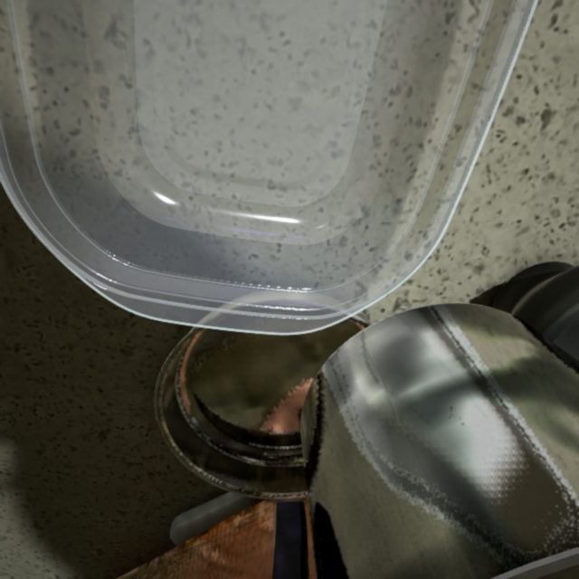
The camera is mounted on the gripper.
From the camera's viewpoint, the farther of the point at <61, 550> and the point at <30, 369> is the point at <61, 550>.
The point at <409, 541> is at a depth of 6 cm.
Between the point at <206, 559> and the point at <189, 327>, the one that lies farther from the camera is the point at <206, 559>.
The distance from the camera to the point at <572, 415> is 7 cm.
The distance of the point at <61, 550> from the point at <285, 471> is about 20 cm.
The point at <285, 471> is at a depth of 24 cm.
